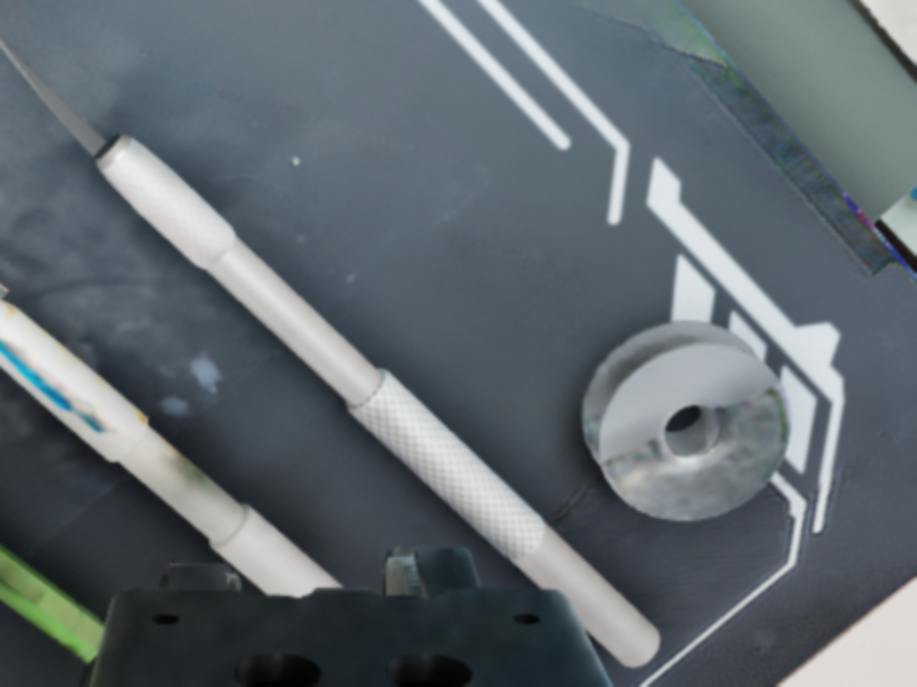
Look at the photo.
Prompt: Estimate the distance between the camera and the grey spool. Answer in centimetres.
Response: Roughly 22.1 centimetres.

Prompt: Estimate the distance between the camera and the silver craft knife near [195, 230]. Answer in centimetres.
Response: Roughly 20.7 centimetres.

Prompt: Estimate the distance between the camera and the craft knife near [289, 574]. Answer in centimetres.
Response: Roughly 22.8 centimetres.

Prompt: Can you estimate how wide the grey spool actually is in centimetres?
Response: Roughly 3.1 centimetres.

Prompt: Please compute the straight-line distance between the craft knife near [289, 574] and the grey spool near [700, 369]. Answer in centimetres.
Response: Roughly 6.8 centimetres.

